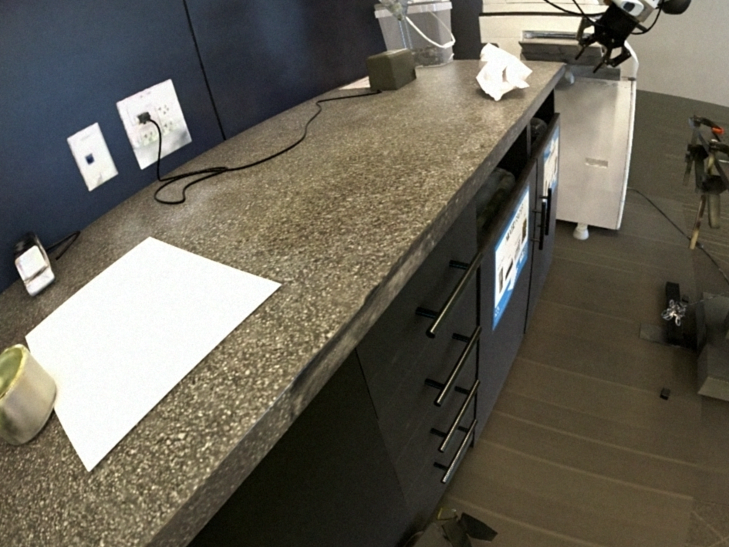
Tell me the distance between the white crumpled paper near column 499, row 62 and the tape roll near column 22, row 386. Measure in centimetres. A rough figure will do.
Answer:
approximately 100 cm
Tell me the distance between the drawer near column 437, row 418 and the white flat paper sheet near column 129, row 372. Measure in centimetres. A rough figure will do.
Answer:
approximately 49 cm
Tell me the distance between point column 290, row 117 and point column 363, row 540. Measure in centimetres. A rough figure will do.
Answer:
approximately 90 cm
